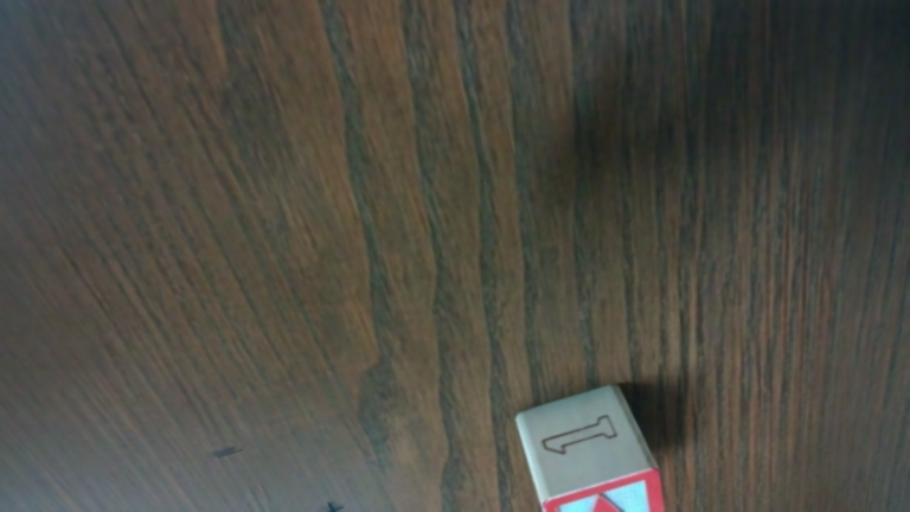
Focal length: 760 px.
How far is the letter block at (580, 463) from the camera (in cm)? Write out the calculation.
True size ≈ 3.0 cm
Edge pixels: (532, 477), (646, 445)
Size in the image = √((646 − 532)² + (477 − 445)²) = 118 px
Distance from the camera = focal length × true size / size in the image = 760 × 3.0 / 118 = 19.3 cm
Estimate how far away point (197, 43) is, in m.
0.14
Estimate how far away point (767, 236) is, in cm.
18.9
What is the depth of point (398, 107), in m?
0.15
